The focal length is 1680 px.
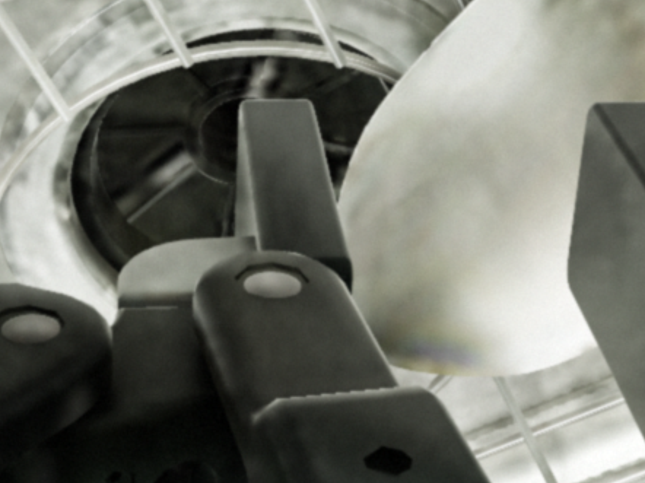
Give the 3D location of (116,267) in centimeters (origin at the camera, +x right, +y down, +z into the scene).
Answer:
(-5.1, 0.7, 41.4)

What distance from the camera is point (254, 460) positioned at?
0.109 meters

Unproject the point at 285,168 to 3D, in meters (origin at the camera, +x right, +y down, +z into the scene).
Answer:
(-0.003, -0.007, 0.152)

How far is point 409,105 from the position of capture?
1.100 ft

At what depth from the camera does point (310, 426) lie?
10.2 centimetres

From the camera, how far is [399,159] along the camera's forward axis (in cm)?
34.6

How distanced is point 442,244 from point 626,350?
0.670ft

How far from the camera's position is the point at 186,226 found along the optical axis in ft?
1.401

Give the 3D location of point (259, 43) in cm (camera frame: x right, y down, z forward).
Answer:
(-1.3, -4.0, 33.6)

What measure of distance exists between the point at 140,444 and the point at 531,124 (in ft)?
0.784

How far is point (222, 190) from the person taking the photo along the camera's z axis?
0.426m

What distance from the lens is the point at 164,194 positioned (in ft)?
1.374

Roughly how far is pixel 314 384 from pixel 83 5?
25.7 cm

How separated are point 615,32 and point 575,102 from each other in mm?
18

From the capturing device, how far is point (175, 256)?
0.463 ft

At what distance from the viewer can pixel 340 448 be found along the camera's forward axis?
0.100 meters

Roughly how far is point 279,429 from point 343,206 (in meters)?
0.242
